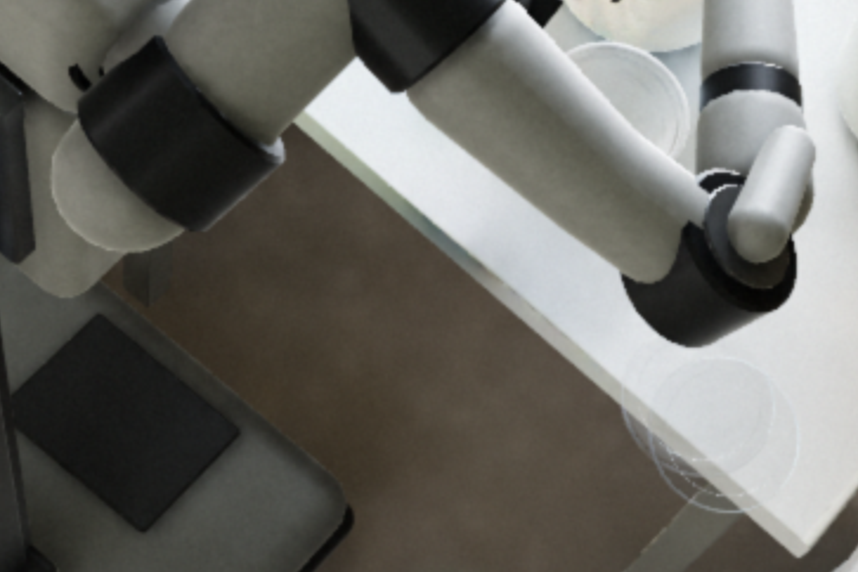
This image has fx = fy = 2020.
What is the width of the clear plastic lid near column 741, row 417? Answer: ~0.4 feet
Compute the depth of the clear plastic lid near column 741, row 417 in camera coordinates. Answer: ~5.2 feet
